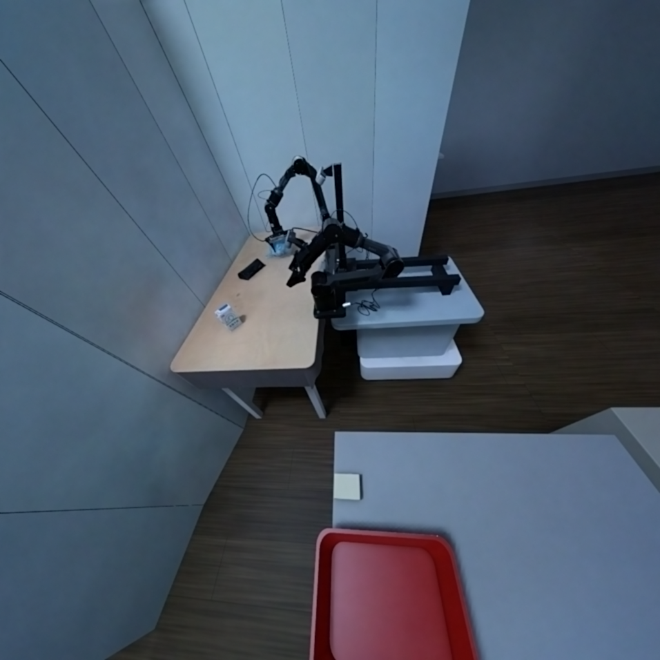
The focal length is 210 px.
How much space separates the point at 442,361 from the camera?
4.238 ft

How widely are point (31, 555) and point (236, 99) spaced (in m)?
1.919

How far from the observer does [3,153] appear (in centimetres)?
48.7

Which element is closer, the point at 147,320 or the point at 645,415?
the point at 645,415

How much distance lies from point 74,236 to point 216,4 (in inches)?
46.56

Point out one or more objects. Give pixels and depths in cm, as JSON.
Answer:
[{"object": "small cream block", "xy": [341, 485], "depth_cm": 51.6}]

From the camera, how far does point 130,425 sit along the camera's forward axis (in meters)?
0.751

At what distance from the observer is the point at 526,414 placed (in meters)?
1.241

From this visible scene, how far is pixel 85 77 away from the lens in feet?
2.105

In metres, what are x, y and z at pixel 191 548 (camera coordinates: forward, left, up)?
(1.043, 0.690, -1.092)

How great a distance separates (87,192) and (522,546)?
57.00 inches

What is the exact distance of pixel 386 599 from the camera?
1.336 feet

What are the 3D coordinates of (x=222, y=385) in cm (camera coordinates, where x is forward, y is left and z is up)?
(92.1, 47.3, -24.6)

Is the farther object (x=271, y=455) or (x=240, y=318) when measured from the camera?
(x=271, y=455)

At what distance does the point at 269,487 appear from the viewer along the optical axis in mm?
1167

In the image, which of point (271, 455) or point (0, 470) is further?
point (271, 455)

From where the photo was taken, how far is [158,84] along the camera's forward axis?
90.0 centimetres

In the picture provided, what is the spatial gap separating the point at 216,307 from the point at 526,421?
1.851 meters
